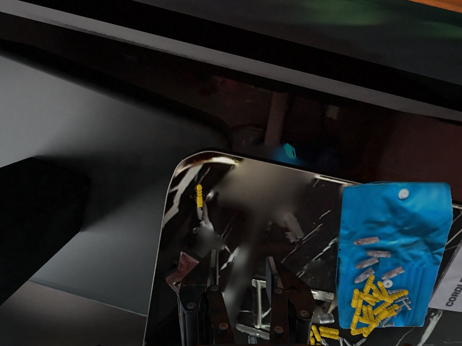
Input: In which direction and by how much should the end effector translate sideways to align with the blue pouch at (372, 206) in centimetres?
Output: Right by 13.0 cm.
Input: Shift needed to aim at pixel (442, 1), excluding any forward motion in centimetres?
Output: Right by 14.3 cm, then up by 18.8 cm.
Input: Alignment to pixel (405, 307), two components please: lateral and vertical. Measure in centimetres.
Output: Right by 18.9 cm, then down by 10.3 cm.
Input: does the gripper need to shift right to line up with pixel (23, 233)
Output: Nope.
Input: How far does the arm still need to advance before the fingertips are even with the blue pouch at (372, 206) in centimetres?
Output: 7.2 cm.
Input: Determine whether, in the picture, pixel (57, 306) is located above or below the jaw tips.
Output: Below.
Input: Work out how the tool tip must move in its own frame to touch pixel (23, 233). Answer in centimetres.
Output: Left by 33.5 cm, then down by 7.4 cm, then forward by 21.2 cm.
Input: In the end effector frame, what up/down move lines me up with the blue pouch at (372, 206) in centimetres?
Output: Up by 2.1 cm.
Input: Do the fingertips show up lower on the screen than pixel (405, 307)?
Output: Nope.
